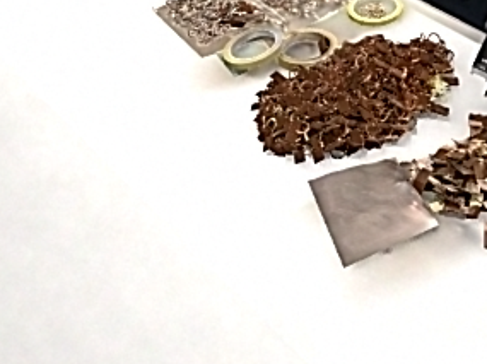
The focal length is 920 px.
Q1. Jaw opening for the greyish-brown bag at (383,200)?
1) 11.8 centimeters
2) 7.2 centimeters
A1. 1

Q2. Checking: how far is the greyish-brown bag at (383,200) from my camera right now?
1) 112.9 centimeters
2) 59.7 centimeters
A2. 1

